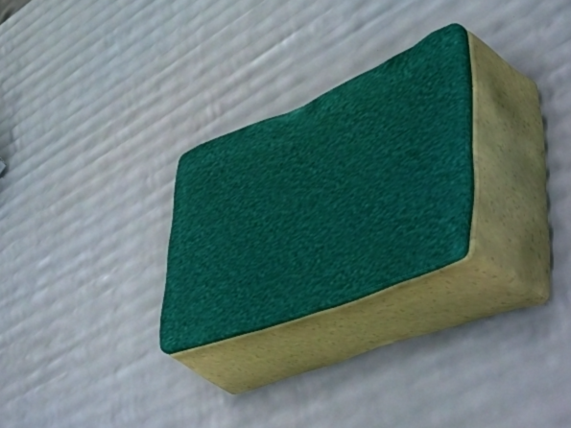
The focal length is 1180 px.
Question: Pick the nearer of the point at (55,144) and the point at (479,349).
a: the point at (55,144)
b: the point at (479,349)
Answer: b

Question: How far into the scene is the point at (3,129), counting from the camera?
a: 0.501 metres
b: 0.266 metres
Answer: a

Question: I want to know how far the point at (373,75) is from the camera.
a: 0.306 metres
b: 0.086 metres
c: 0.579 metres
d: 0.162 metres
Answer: a

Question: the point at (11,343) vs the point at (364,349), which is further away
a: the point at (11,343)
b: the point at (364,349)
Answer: a

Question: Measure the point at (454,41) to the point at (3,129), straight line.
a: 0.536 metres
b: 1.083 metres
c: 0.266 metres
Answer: c

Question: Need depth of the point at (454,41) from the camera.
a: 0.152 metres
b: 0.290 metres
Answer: b

